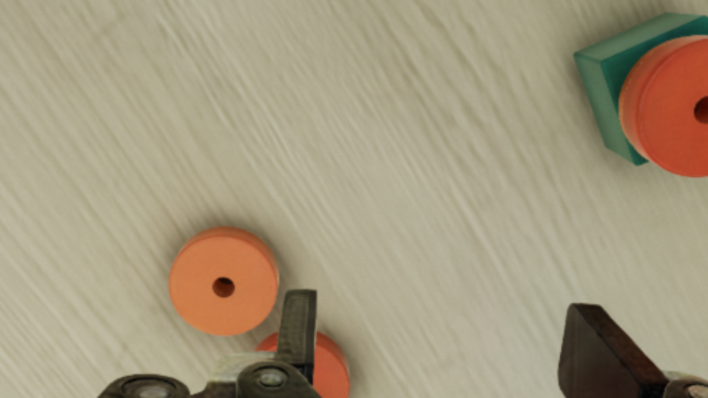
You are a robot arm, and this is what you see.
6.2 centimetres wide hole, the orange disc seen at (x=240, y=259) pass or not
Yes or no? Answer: Yes.
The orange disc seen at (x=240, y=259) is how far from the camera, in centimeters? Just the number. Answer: 22.9
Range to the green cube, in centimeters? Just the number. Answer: 20.0
